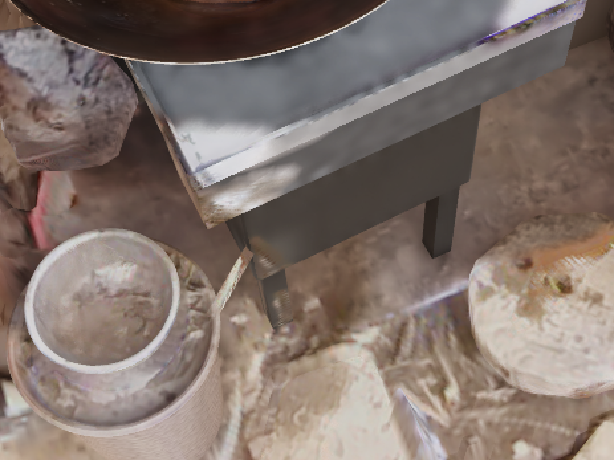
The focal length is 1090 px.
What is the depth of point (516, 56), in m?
1.16
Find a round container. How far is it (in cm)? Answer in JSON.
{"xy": [106, 279], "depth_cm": 145.5}
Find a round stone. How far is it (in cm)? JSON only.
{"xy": [544, 330], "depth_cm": 168.3}
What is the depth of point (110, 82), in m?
1.33
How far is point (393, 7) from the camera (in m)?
1.15
